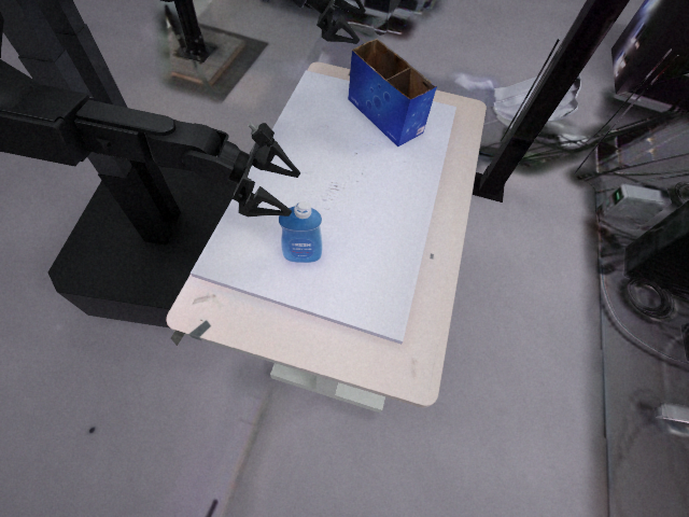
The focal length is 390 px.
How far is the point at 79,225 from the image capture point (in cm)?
140.4

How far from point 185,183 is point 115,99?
21.59 inches

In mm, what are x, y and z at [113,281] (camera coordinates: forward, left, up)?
(1307, 770, -77)

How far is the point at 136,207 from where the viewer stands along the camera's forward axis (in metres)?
1.205

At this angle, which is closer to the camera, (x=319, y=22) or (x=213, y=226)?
(x=319, y=22)

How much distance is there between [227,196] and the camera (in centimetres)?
151.4

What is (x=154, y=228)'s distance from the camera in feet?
4.274

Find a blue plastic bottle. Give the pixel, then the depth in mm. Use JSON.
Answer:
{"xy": [294, 229], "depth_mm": 798}

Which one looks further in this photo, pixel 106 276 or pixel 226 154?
pixel 106 276

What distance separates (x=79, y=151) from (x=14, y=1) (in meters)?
0.310

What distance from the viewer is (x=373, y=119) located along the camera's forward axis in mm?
1160

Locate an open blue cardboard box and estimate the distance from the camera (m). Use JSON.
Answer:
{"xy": [380, 96], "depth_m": 1.074}

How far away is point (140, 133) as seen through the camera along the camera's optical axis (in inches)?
25.08

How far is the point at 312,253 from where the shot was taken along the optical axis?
888 mm

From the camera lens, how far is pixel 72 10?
81.7 cm

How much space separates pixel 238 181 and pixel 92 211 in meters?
1.051

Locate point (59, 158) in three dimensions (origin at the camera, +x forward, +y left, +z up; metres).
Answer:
(0.645, 0.468, 0.164)

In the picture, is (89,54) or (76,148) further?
(89,54)

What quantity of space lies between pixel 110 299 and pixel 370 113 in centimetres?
101.7
